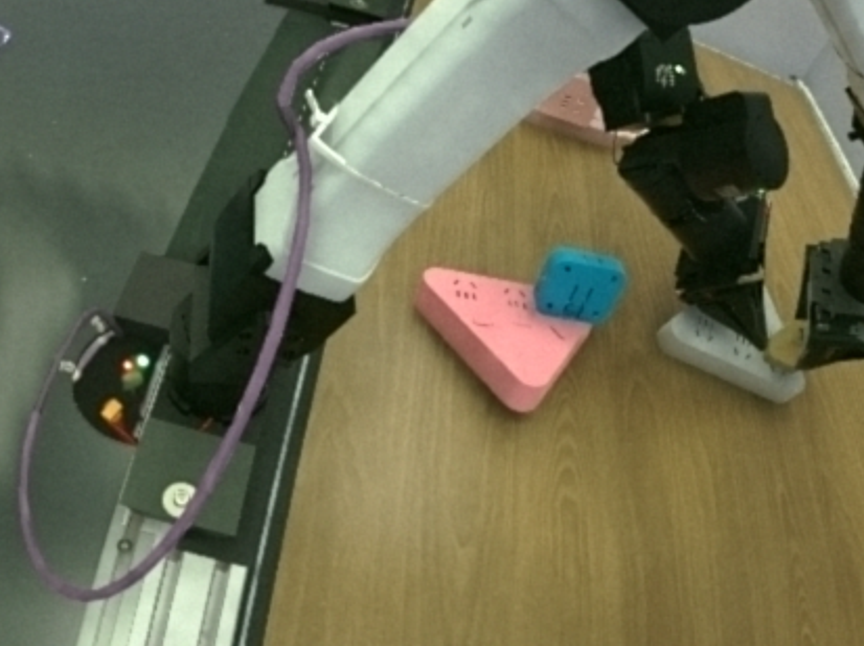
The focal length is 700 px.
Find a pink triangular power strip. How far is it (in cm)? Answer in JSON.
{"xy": [524, 356], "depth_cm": 50.2}
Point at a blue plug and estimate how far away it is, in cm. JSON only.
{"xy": [590, 289], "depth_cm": 53.6}
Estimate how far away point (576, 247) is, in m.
0.665
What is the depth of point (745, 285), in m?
0.522
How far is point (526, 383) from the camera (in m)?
0.481
